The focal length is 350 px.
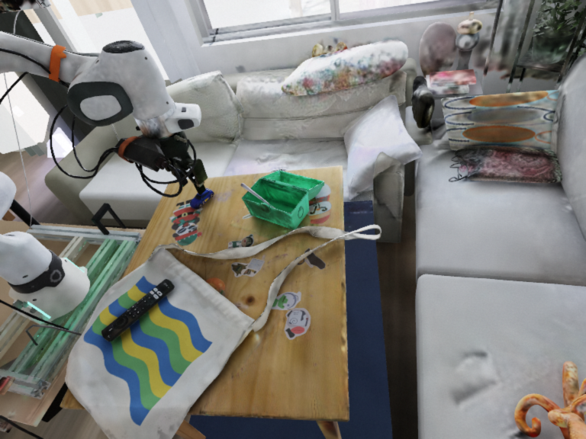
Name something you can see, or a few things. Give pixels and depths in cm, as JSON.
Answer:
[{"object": "patterned pillow", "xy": [378, 68], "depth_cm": 180.1}, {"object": "tote bag", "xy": [186, 341], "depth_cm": 64.0}, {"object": "green container", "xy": [284, 186], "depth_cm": 80.9}, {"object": "white pillow", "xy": [397, 142], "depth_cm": 161.2}, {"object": "red cushion", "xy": [507, 161], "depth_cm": 148.2}, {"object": "blue toy car", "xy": [202, 199], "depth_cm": 89.6}]

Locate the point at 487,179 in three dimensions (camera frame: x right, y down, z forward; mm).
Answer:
(813, -168, 1452)

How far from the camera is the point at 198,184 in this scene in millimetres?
812

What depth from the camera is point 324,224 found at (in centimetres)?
78.3

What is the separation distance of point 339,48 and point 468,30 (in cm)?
67.0

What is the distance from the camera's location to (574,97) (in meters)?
1.40

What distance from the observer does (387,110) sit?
1764 millimetres

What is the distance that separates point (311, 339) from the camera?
605 mm

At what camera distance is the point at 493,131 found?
62.01 inches

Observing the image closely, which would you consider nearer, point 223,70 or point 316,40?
point 316,40

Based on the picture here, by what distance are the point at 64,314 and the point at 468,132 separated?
1.72 m

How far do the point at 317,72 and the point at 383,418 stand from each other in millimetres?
1652

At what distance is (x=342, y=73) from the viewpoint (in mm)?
1862

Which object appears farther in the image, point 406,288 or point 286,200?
point 406,288

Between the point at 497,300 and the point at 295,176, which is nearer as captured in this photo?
the point at 295,176

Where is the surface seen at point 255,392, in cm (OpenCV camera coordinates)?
(-6.1, 28.0, 56.0)

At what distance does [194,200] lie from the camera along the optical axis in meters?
0.90

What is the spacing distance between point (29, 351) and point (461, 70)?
7.420ft
